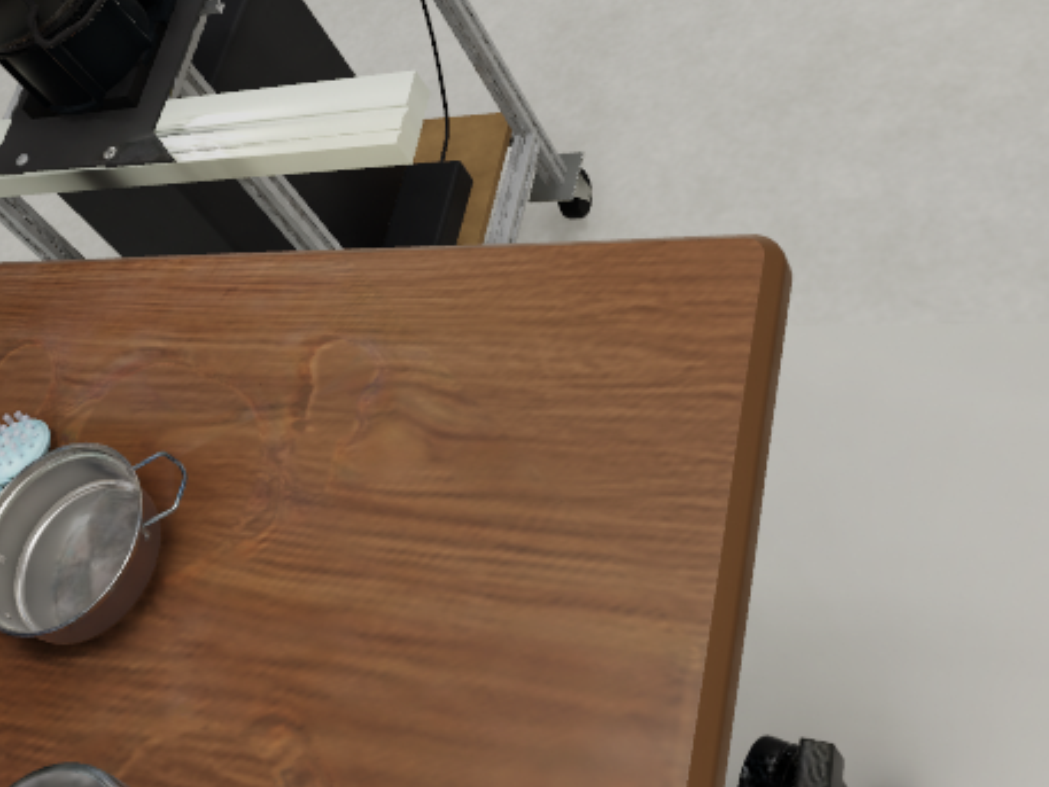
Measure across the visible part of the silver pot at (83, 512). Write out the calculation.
Real size ≈ 9.9 cm
Edge pixels: (18, 635), (120, 454)
Size in the image = √((120 - 18)² + (635 - 454)²) = 208 px
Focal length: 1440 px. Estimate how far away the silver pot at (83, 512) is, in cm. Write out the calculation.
Depth = focal length · real size / size in the image = 1440 · 9.9 / 208 = 68.5 cm
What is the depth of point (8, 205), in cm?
116.1
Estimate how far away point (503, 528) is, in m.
0.627
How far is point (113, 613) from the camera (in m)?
0.687
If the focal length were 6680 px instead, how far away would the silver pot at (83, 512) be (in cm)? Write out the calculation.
Depth = focal length · real size / size in the image = 6680 · 9.9 / 208 = 317.9 cm
